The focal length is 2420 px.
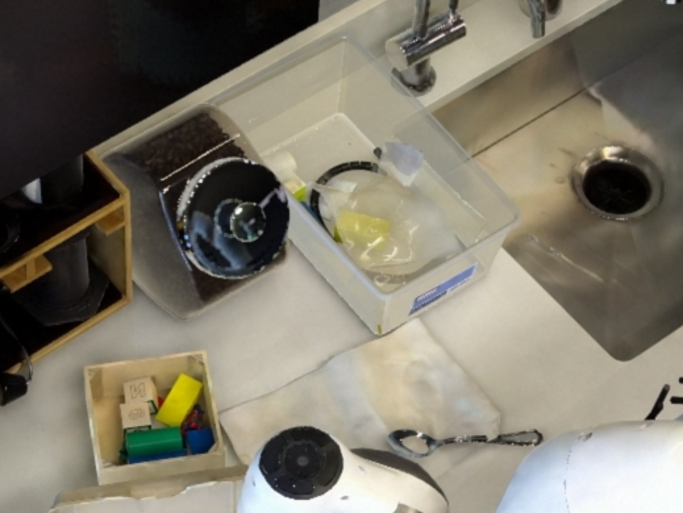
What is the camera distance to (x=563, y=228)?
2.98m

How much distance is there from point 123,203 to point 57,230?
0.262 feet

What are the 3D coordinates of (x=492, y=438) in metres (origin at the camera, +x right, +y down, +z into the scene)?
(0.161, 0.194, 2.582)

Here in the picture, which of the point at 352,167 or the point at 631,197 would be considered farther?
the point at 631,197

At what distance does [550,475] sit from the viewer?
1888 millimetres

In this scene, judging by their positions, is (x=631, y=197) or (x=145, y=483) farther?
(x=631, y=197)

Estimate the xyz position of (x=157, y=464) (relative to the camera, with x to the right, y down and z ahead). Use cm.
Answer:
(-18.9, 21.4, 248.2)

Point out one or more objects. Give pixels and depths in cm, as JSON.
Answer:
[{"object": "black curved band", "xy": [352, 165], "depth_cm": 278.3}, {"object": "clear plastic bin", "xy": [307, 82], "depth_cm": 277.3}]

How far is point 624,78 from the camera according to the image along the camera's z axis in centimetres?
312.0

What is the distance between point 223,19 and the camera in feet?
6.66

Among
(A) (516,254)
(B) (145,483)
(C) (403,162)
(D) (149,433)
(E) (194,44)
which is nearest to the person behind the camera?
(E) (194,44)

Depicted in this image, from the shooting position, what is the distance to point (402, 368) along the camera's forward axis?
8.622 feet

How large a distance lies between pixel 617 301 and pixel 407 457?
463mm

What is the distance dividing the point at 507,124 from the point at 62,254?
0.72 m

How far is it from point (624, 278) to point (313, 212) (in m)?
0.43

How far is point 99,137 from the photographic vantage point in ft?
6.66

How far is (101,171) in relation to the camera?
8.283 feet

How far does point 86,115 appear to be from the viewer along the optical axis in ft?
6.54
